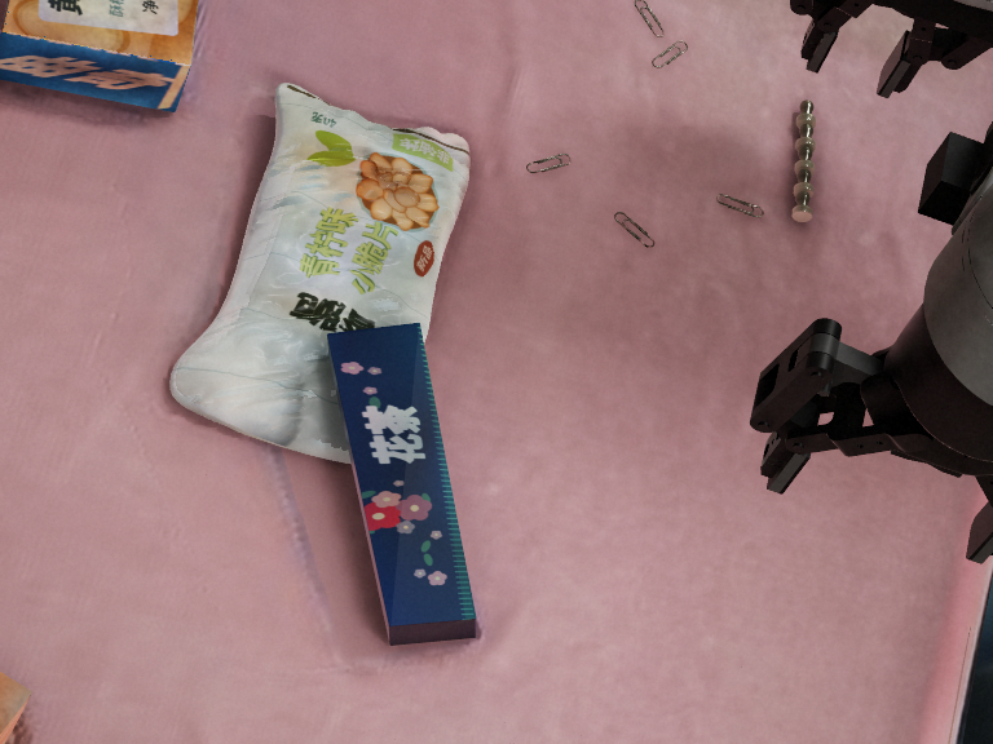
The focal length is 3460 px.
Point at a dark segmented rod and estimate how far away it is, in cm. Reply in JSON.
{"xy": [806, 106], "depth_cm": 198.9}
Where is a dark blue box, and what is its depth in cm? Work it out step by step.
Position in the image: (409, 437)
Endpoints: (372, 328), (432, 641)
Apparent span = sqrt((432 - 372)^2 + (641 - 328)^2) = 319 px
True span: about 16.6 cm
Distance = focal length * true span / apparent span = 3460 * 16.6 / 319 = 180.1 cm
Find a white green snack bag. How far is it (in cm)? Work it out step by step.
Position in the image: (374, 212)
Endpoints: (243, 245), (430, 313)
Apparent span = sqrt((430 - 243)^2 + (313 - 245)^2) = 199 px
True span: about 10.6 cm
Distance = focal length * true span / apparent span = 3460 * 10.6 / 199 = 184.3 cm
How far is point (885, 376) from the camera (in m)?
1.382
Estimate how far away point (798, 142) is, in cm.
197.6
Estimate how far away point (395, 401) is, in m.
1.768
